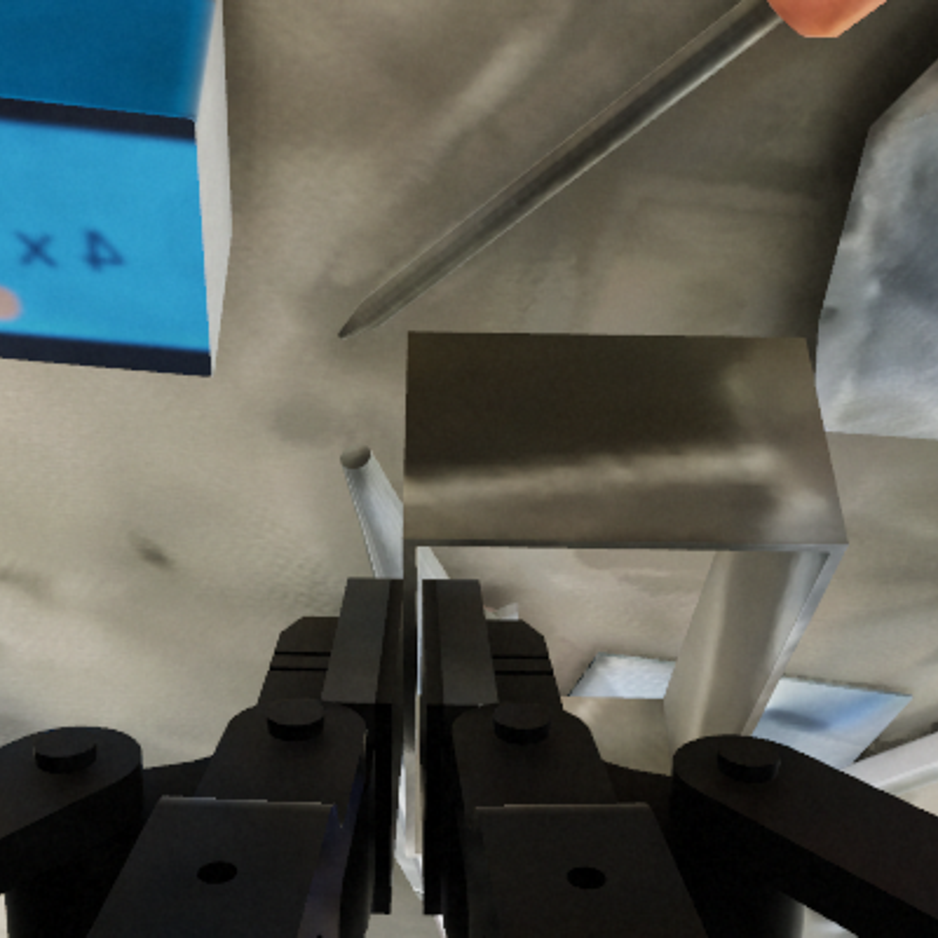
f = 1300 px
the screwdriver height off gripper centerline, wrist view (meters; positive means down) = -0.04
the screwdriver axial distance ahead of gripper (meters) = 0.07
